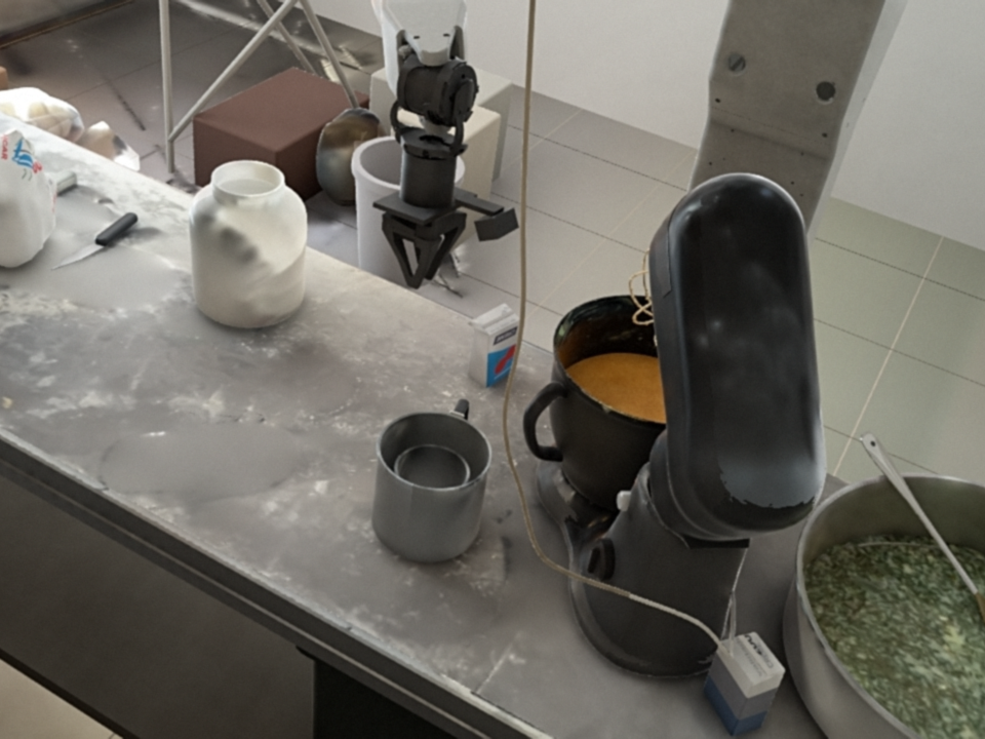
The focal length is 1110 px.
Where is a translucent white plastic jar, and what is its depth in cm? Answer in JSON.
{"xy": [243, 205], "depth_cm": 140.1}
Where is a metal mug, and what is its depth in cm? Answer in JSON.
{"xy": [426, 518], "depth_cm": 117.1}
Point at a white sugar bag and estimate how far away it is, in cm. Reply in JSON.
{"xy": [21, 195], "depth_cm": 150.2}
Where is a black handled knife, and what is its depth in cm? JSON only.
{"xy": [128, 222], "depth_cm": 164.0}
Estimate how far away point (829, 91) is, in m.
1.473
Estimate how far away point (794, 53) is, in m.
1.396
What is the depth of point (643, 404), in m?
1.246
